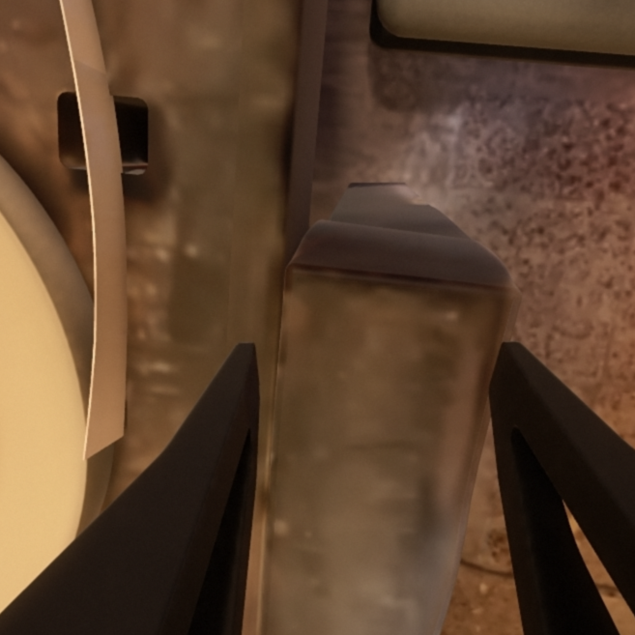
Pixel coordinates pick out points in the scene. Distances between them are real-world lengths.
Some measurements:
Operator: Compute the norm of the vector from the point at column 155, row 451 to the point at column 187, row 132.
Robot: The real-world distance between the point at column 155, row 451 and the point at column 187, row 132 is approximately 9.9 centimetres.
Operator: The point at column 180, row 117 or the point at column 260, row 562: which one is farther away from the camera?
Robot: From the camera's viewpoint, the farther of the point at column 180, row 117 and the point at column 260, row 562 is the point at column 260, row 562.
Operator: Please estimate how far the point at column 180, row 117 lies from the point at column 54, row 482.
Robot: Straight-line distance, the point at column 180, row 117 to the point at column 54, row 482: 11.0 centimetres.
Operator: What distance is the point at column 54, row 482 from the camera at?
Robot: In this image, the depth of the point at column 54, row 482 is roughly 18.2 centimetres.
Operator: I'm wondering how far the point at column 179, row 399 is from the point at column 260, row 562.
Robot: The Euclidean distance from the point at column 260, row 562 to the point at column 179, row 399 measures 6.7 centimetres.
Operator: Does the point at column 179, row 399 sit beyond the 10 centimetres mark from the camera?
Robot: Yep.
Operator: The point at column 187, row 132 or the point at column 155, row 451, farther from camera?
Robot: Comparing how far the point at column 187, row 132 and the point at column 155, row 451 are from the camera, the farther is the point at column 155, row 451.
